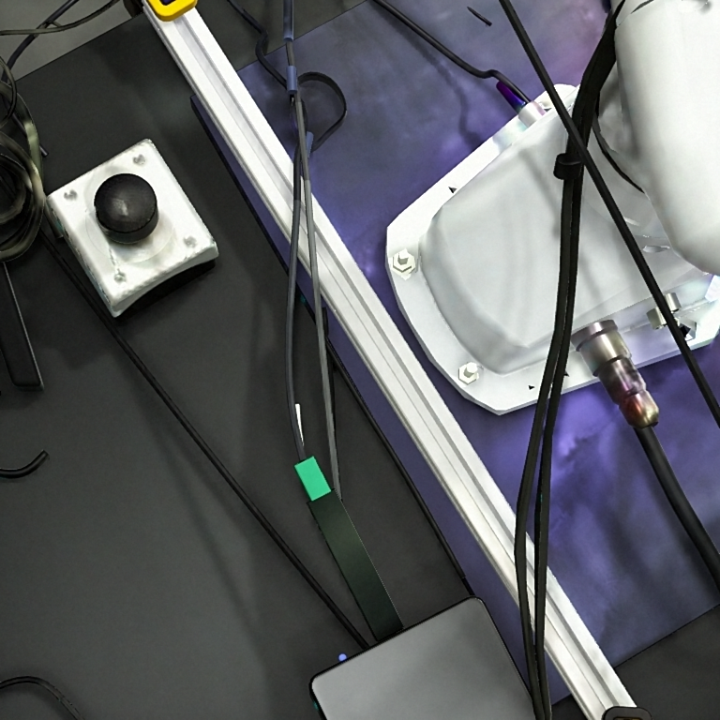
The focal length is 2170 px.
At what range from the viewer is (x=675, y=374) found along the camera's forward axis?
133.5 centimetres

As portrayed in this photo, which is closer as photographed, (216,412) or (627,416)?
(627,416)

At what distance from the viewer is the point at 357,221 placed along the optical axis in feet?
4.43

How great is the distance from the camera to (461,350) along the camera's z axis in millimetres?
1314

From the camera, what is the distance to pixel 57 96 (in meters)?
1.39

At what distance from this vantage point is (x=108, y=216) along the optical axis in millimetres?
1271

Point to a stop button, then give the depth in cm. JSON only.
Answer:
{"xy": [164, 246], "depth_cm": 130.6}

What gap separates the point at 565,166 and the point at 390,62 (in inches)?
11.97

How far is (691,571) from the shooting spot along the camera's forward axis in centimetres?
130.9

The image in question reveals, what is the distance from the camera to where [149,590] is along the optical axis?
1.32m

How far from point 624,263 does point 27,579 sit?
0.41 metres

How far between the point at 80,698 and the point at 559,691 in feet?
0.94

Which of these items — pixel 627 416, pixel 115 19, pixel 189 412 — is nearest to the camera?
pixel 627 416

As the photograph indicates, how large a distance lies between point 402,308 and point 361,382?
0.170ft

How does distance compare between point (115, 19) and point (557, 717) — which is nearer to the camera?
point (557, 717)

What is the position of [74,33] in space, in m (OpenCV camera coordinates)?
(-0.299, -0.343, 2.271)

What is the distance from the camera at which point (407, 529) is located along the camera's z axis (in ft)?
4.37

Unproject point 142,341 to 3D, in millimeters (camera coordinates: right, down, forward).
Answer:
(-136, -11, 1354)
